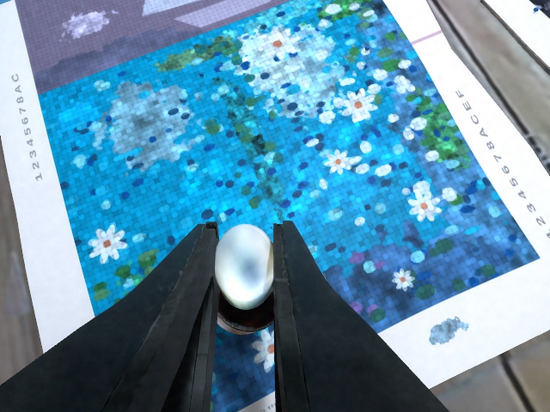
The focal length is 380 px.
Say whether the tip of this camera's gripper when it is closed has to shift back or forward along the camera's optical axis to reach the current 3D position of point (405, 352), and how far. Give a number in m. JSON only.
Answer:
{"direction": "forward", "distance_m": 0.062}

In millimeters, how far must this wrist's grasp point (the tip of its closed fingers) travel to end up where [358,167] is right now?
108

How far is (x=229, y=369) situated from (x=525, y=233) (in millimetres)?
151

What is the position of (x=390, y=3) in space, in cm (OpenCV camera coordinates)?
(6.9, -12.1, 22.7)

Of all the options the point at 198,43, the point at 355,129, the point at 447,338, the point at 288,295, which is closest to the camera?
the point at 288,295

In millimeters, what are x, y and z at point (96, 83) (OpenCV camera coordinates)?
(-100, -69, 214)

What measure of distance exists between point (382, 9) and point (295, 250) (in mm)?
201

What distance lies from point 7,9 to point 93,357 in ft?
0.883

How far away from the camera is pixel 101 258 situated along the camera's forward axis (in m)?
0.183

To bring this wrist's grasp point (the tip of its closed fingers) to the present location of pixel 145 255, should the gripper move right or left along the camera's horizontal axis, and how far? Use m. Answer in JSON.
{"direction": "left", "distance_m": 0.054}

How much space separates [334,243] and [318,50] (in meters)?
0.112

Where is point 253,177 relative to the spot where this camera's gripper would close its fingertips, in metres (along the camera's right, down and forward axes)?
(-0.003, -0.024, 0.091)

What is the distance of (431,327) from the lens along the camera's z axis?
0.169m

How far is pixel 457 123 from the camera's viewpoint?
0.200m

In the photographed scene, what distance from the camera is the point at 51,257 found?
0.600 feet

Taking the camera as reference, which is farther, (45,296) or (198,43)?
(198,43)

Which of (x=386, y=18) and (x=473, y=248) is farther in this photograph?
(x=386, y=18)

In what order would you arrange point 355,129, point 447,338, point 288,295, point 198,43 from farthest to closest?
1. point 198,43
2. point 355,129
3. point 447,338
4. point 288,295

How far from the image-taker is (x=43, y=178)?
197 millimetres

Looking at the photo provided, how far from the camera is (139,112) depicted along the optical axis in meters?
0.208

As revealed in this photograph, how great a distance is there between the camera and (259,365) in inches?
6.53

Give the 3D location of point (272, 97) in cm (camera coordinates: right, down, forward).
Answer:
(-0.1, -5.9, 20.8)

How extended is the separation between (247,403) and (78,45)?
214 millimetres

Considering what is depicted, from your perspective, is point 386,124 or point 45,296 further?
point 386,124

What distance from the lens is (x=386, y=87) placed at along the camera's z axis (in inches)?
8.20

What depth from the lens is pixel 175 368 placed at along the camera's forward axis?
6.0 centimetres

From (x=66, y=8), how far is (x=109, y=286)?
174 mm
